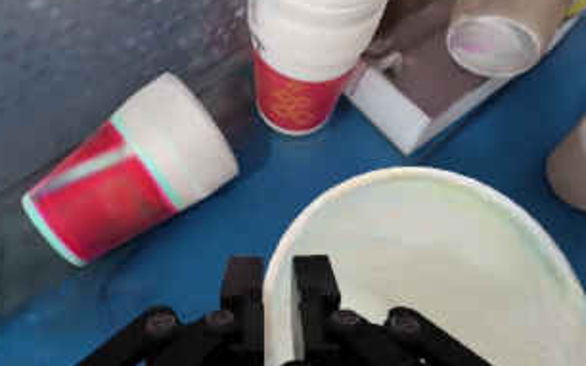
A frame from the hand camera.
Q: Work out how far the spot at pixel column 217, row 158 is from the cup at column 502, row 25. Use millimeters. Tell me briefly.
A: Around 184 mm.
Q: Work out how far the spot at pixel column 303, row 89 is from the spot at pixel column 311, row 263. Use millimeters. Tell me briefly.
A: Around 201 mm.
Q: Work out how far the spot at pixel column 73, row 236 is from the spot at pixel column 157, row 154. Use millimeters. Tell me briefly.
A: Around 63 mm.
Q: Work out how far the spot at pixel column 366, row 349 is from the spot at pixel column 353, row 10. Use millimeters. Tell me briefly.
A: Around 201 mm.
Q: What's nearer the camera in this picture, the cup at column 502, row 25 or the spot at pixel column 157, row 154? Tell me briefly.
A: Going with the spot at pixel column 157, row 154.
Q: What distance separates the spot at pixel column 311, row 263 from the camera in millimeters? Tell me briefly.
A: Looks like 102 mm.
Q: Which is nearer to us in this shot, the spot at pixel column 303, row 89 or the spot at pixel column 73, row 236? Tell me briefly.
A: The spot at pixel column 73, row 236.
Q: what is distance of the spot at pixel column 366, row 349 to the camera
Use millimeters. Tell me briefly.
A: It's 75 mm away.
